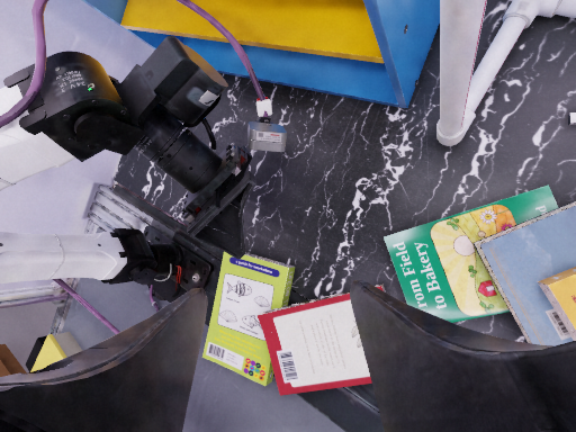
Query: Looking at this photo, what's the depth of the white pipe stand at (462, 34) (cm)?
Result: 20.3 cm
Query: Need depth of the book at (549, 232) from the camera. In cm, please.
Result: 34.9 cm
Query: For this image, determine the depth of the spot at (327, 393). In cm, please.
Result: 49.5 cm
Query: How far is the spot at (173, 151) from where the picture was taken (cm)?
Result: 34.8 cm
Query: From this vantage point, how far off is the spot at (407, 159) (cm)?
Result: 47.0 cm
Query: Which lies at the greater depth: the spot at (466, 237) or the spot at (332, 321)?
Result: the spot at (332, 321)
Query: I need the actual distance from the white pipe stand at (462, 34) to the spot at (466, 237), not the on-screen one. In cm, please.
Result: 27.5 cm
